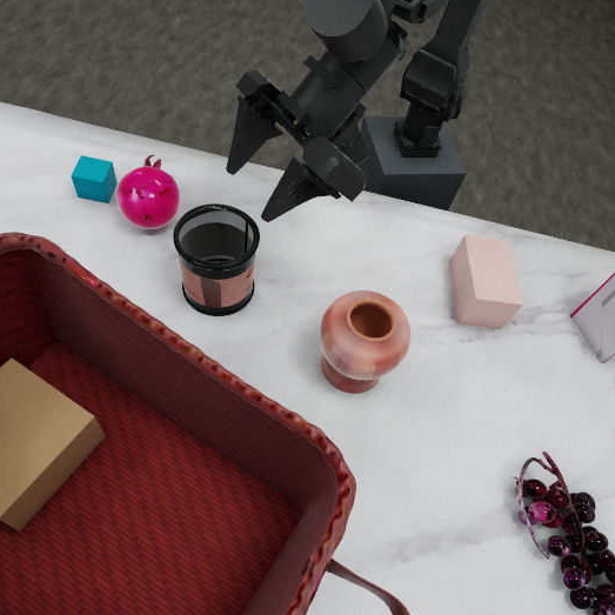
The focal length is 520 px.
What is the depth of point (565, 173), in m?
2.03
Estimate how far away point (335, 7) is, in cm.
40.6
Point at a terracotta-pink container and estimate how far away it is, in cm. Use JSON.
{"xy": [375, 323], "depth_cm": 58.2}
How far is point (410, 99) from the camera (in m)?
0.79
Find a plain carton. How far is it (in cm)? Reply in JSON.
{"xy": [33, 448], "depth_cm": 45.8}
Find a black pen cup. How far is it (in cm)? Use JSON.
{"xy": [207, 285], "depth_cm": 57.4}
